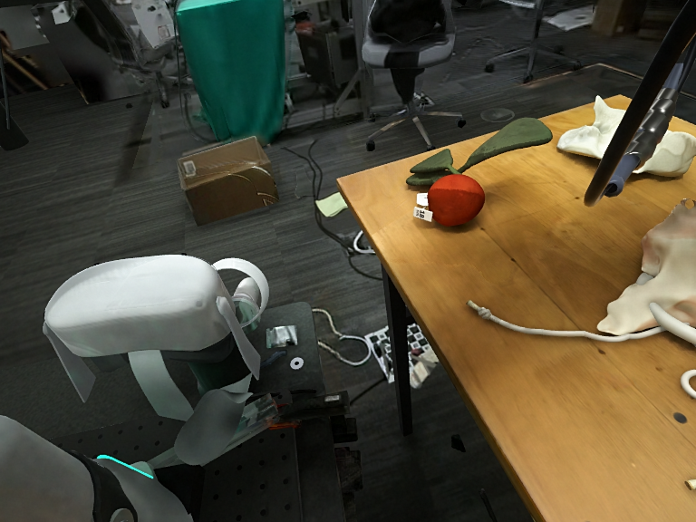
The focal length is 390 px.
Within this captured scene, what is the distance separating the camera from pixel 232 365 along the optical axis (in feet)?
1.582

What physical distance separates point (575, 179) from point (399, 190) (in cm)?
26.5

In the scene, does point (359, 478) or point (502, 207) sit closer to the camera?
point (359, 478)

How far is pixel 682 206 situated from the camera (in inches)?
17.07

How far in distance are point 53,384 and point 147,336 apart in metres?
0.346

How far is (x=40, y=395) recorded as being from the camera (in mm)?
582

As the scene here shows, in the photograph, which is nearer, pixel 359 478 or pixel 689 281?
pixel 689 281

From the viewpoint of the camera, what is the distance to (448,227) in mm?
553

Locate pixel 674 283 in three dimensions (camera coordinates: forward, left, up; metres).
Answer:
(0.403, -0.334, -0.023)

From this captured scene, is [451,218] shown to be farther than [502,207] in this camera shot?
No

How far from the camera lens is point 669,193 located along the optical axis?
1.792 ft

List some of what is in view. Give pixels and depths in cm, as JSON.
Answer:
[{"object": "controller", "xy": [245, 298], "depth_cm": 52.6}, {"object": "red plush toy", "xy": [449, 188], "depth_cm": 51.0}, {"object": "thin white rope", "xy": [481, 311], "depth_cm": 43.3}, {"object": "headset", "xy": [185, 314], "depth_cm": 36.9}, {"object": "thick white rope", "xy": [686, 331], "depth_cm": 37.4}]

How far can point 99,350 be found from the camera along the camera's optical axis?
1.276 feet

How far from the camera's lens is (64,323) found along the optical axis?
36.4 centimetres

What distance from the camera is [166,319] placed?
36.8cm

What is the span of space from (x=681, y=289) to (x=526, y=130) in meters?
0.239

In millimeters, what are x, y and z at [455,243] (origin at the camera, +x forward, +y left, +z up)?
(528, -144, 24)

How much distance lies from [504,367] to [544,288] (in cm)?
12.1
